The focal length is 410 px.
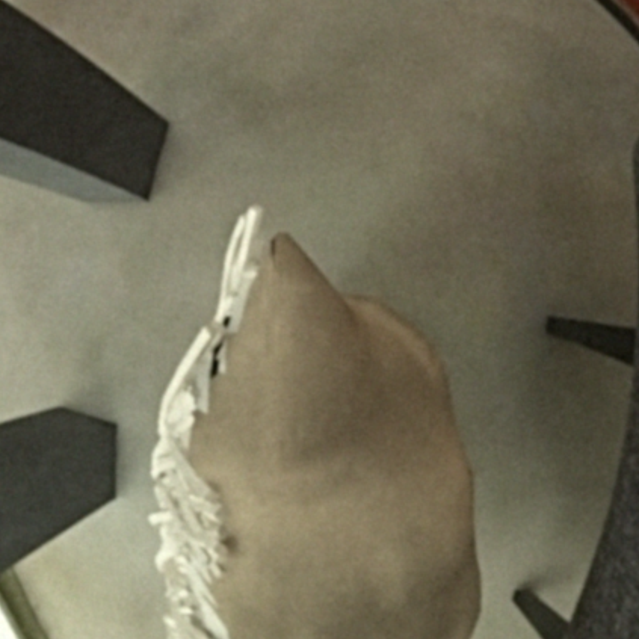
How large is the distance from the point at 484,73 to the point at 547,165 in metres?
0.172

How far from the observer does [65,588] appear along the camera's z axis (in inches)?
25.02

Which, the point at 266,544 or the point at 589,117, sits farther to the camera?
the point at 589,117

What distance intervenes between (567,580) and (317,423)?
0.670 meters

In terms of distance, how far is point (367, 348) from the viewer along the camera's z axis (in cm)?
10.8

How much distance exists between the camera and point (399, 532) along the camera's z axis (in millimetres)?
89

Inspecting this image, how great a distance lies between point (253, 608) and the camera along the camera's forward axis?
8.5 cm

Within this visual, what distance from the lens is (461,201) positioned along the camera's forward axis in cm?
52.3

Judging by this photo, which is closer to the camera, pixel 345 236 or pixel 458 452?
pixel 458 452

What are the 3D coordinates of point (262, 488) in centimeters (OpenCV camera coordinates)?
(-1.2, 3.4, 7.7)

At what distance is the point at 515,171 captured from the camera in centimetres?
51.1

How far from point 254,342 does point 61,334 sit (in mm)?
699

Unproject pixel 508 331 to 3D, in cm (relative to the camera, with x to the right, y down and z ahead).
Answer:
(25.0, 0.8, 50.7)

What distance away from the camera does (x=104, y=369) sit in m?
0.611

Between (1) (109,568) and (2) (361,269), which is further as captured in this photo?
(1) (109,568)

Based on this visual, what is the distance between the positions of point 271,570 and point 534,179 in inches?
23.15

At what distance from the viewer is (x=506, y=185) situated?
513 millimetres
